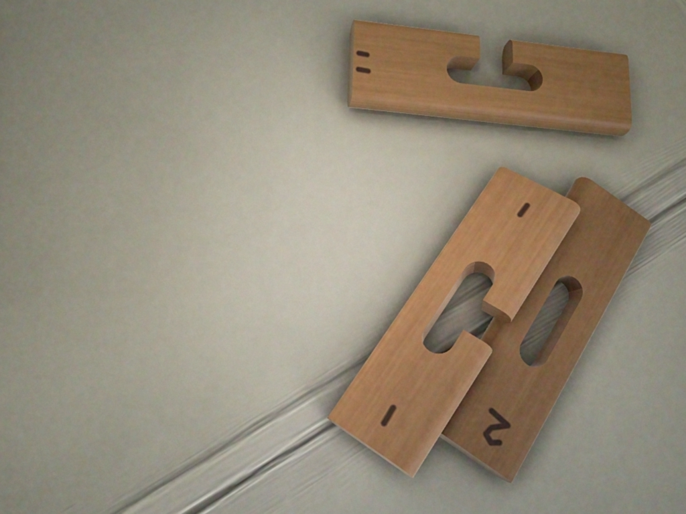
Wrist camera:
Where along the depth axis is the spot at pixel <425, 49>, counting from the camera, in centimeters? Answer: roughly 21.0 centimeters
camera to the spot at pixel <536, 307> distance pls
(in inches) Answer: roughly 7.9 inches
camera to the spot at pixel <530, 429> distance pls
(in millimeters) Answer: roughly 192 millimeters
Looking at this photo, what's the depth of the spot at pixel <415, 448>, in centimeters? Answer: roughly 17.7 centimeters
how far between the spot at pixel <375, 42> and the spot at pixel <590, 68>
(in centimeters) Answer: roughly 7.2 centimeters
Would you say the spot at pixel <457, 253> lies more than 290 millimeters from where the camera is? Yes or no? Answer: no
